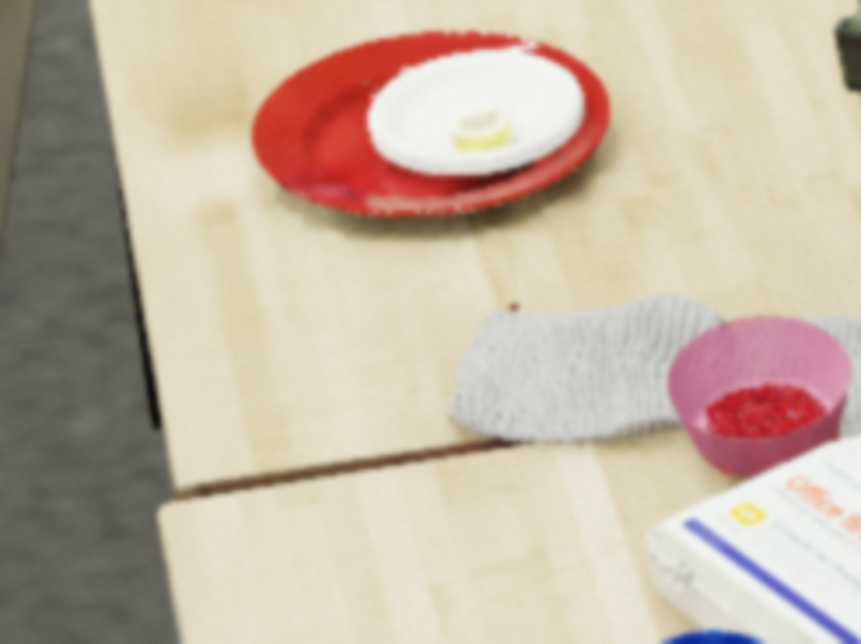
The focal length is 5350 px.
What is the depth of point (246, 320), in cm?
368.2
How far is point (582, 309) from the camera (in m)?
3.649
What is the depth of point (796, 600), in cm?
321.3
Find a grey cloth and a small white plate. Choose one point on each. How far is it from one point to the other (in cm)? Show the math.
Grey cloth: pixel (575, 358), depth ≈ 354.2 cm
Small white plate: pixel (547, 96), depth ≈ 386.5 cm
Offset across the image ≈ 16.9 cm
Depth offset = 386.5 - 354.2 = 32.3 cm
Distance = sqrt(offset across the image^2 + depth offset^2) = sqrt(16.9^2 + 32.3^2) = 36.5 cm
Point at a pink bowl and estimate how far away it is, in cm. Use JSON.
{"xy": [747, 355], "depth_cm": 351.1}
